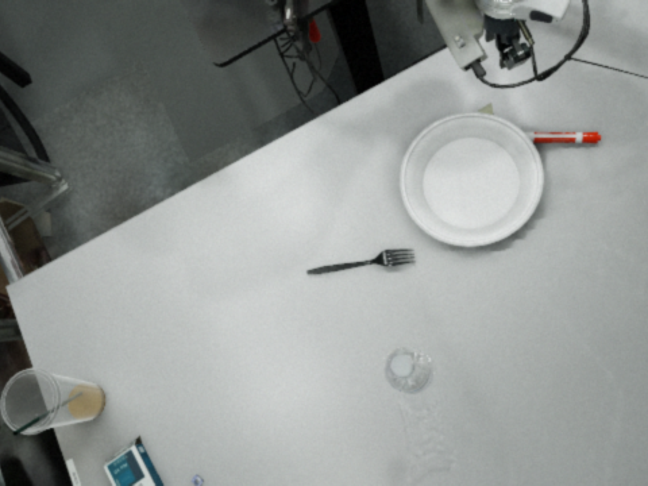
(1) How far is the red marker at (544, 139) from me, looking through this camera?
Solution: 111.8 centimetres.
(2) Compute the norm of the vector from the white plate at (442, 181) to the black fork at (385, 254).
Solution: 15.5 centimetres.
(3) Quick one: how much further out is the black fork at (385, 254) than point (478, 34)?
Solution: 18.0 centimetres.
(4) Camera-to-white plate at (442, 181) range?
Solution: 114.8 centimetres.
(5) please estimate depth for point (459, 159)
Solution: 115.0 centimetres.
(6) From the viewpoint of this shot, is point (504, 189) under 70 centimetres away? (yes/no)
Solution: No.
